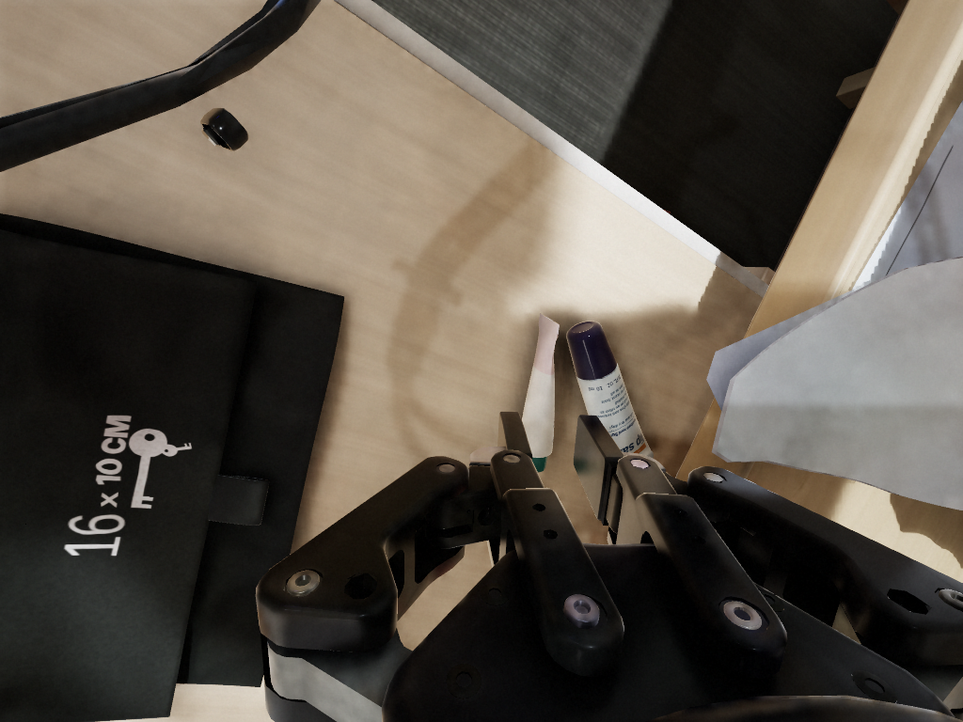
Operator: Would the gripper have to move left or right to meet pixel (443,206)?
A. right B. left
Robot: B. left
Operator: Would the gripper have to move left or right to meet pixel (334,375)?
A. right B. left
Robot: B. left
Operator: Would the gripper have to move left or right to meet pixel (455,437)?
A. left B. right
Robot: A. left
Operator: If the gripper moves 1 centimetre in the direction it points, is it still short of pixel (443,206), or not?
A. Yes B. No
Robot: A. Yes
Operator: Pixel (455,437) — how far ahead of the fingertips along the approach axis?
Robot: 23 millimetres
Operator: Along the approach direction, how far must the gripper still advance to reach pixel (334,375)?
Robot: 11 millimetres
